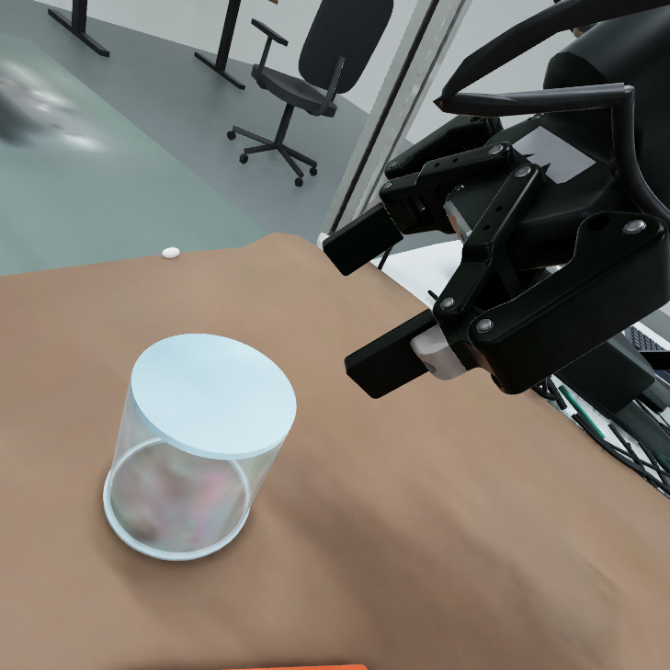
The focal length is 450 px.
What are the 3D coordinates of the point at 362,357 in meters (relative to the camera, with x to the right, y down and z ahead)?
(0.010, 0.009, 0.162)

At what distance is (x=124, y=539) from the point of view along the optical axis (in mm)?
239

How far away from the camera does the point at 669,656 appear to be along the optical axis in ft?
1.083

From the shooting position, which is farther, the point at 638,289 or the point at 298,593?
the point at 298,593

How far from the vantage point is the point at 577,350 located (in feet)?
0.445

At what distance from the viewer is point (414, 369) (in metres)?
0.167

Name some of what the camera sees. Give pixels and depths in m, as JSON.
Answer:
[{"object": "clear cup", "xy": [164, 477], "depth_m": 0.205}]

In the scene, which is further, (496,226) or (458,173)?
(458,173)

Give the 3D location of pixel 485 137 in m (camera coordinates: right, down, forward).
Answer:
(0.070, -0.090, 0.216)

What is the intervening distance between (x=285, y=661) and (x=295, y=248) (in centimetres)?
48.6

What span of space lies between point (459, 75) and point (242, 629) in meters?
0.262

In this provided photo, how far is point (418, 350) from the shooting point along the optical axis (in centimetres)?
15.2

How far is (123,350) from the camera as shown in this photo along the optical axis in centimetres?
35.2

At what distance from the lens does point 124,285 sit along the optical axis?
41.3cm

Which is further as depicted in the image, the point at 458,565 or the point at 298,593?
the point at 458,565

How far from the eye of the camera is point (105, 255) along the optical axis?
164.9 centimetres

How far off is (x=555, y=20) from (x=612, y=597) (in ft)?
1.419

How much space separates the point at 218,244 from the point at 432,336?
2.010 m
